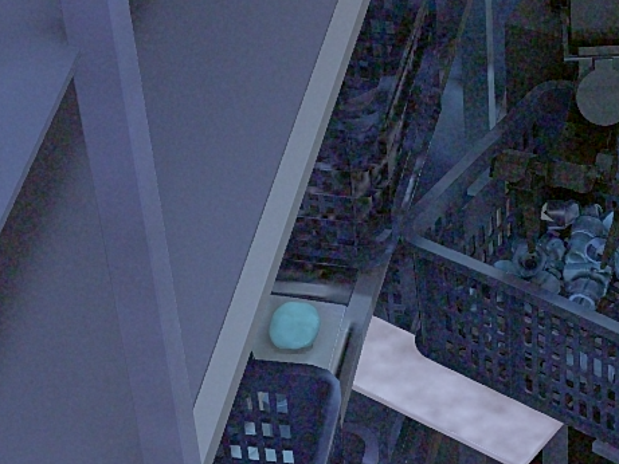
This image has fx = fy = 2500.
**Question:** Do you think the metal shelf rack at column 122, row 185 or the surface at column 578, row 184 is closer to the camera?
**Answer:** the metal shelf rack at column 122, row 185

**Question:** How far is the surface at column 151, row 227 from where the picture was taken?
**Answer:** 1.75 m

**Question:** Let me know how far beyond the surface at column 289, row 179 the surface at column 608, row 192 sits along the viewing direction.
**Answer:** 0.37 m

